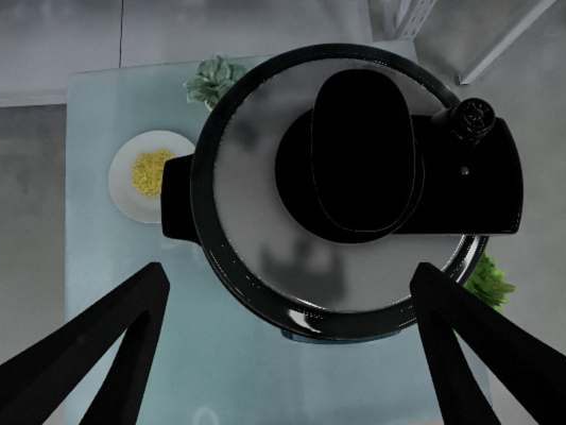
Is the pressure cooker lid seen at <290, 217> more than 10 centimetres from where the picture was taken? Return a boolean.
Answer:
true
depth from camera for the spot at pixel <230, 370>
I need it in cm. Digits only.
Answer:
39.7
Who's closer to the camera, the spot at pixel <225, 327> or the spot at pixel <241, 252>?
Answer:
spot at pixel <241, 252>
between the spot at pixel <332, 305> and the white plate seen at <163, 140> which is further from camera
Answer:
white plate seen at <163, 140>
How far does the camera sit from the spot at pixel <293, 215> (cm)? Digits only.
Answer:
17.8
